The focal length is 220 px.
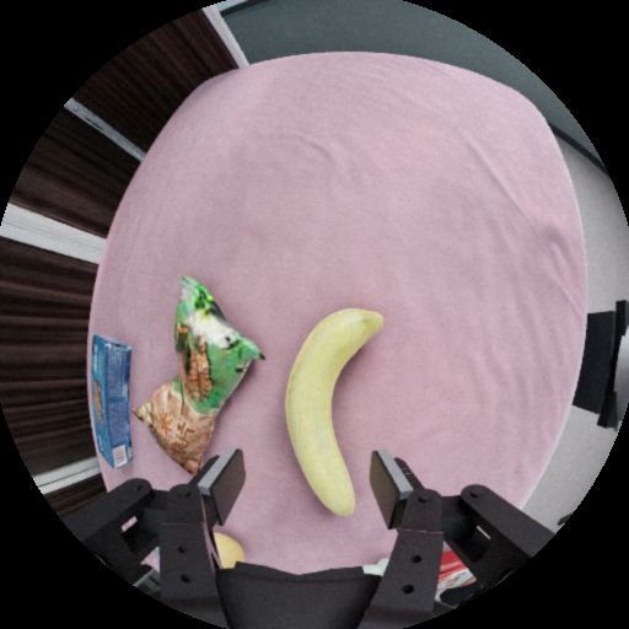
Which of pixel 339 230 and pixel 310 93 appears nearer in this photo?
pixel 339 230

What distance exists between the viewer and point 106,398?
19.0cm

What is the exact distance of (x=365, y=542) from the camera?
152 millimetres

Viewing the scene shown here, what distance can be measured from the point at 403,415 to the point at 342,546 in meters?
0.186

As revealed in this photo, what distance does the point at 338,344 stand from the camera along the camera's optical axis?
144 mm

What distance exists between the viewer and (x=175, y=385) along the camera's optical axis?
192 millimetres

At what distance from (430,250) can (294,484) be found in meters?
0.249

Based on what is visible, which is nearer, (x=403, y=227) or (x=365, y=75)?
(x=403, y=227)

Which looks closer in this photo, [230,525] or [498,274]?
[498,274]

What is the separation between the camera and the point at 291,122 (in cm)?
20.5

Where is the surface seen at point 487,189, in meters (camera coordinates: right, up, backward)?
(0.174, 0.126, -0.154)

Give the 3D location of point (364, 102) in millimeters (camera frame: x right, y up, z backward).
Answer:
(62, 266, -188)

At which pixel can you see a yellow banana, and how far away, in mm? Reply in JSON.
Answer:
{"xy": [323, 371], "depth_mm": 145}

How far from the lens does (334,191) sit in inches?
7.35

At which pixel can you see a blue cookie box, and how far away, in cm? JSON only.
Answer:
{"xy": [103, 375], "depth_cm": 18.8}

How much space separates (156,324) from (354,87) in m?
0.406

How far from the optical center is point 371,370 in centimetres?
17.0

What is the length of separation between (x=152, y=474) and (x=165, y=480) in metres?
0.031

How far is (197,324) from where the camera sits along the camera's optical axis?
17.5cm
